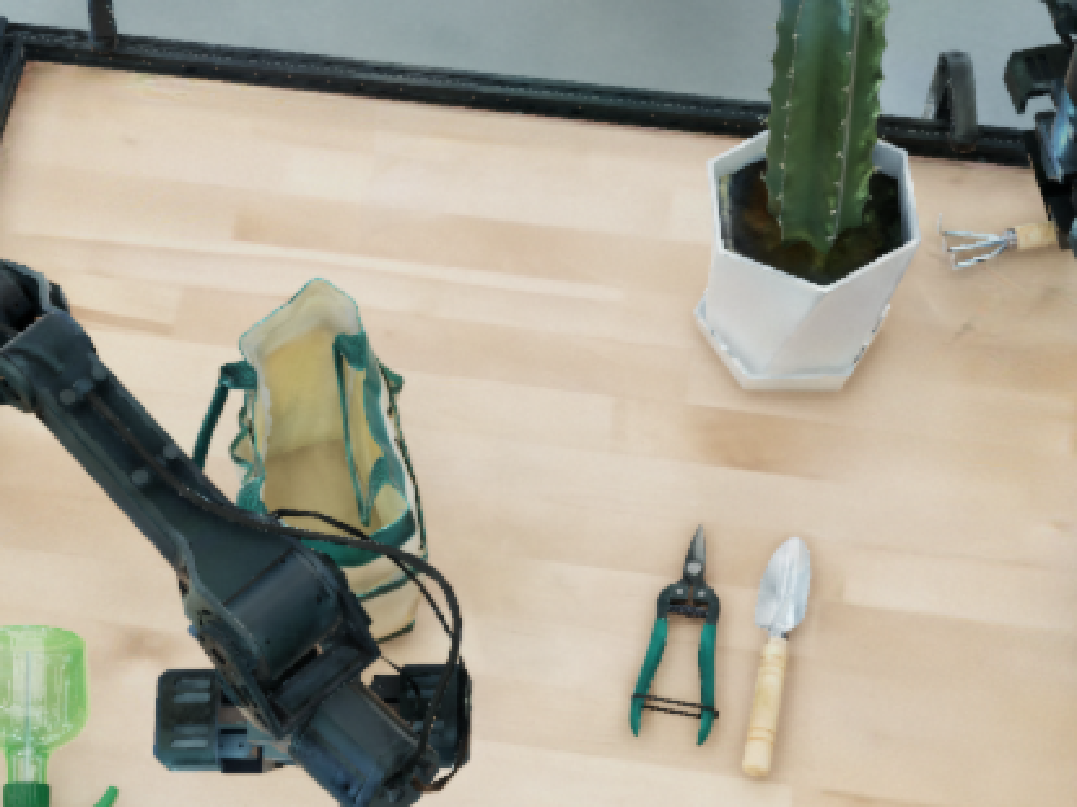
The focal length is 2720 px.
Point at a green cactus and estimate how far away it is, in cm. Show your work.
Location: (816, 169)
Endpoints: (770, 104), (879, 112)
Apparent size = sqrt((879 - 770)**2 + (112 - 104)**2) = 109 px
Physical size ~ 6.7 cm
Distance from the camera = focal length * physical size / apparent size = 2720 * 6.7 / 109 = 167.2 cm
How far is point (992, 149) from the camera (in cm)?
194.5
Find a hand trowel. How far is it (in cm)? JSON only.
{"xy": [787, 598], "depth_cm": 179.6}
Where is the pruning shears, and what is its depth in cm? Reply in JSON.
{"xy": [691, 564], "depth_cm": 180.5}
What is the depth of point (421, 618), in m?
1.813
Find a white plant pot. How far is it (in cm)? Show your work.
Location: (792, 291)
Endpoints: (711, 256), (905, 273)
Apparent size = sqrt((905 - 711)**2 + (273 - 256)**2) = 195 px
Physical size ~ 12.8 cm
Distance from the camera = focal length * physical size / apparent size = 2720 * 12.8 / 195 = 178.5 cm
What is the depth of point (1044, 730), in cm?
173.8
